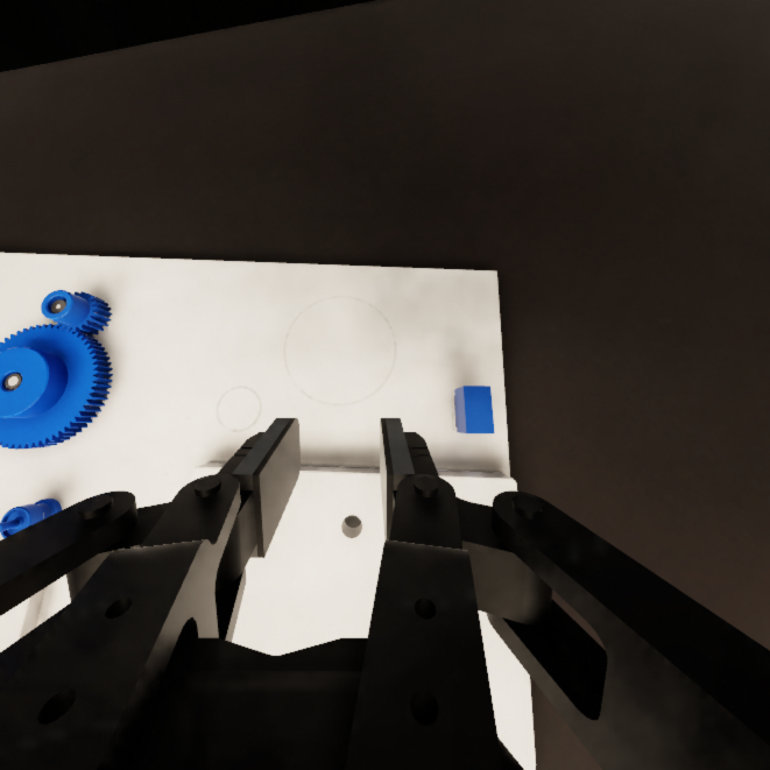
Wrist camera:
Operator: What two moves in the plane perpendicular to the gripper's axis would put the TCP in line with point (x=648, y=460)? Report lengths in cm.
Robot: right by 15.8 cm, down by 3.6 cm
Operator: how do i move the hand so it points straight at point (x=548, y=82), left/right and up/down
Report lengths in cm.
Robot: right by 13.9 cm, up by 20.3 cm
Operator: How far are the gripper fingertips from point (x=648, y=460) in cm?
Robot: 17.2 cm
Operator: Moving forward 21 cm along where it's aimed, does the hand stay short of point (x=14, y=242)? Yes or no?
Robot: no
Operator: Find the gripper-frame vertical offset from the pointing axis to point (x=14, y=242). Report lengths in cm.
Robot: up by 8.2 cm
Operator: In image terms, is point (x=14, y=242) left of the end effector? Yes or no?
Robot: yes
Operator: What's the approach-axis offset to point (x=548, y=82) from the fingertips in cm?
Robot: 16.2 cm
